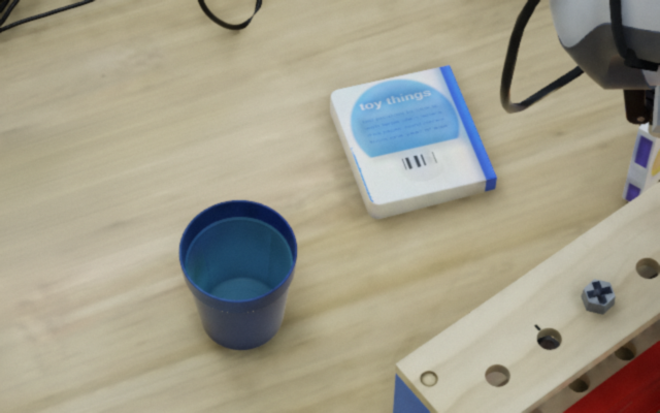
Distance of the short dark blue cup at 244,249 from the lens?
1.37 m
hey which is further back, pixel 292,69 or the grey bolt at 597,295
pixel 292,69
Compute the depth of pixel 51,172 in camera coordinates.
1.44 m
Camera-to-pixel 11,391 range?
1.35 m
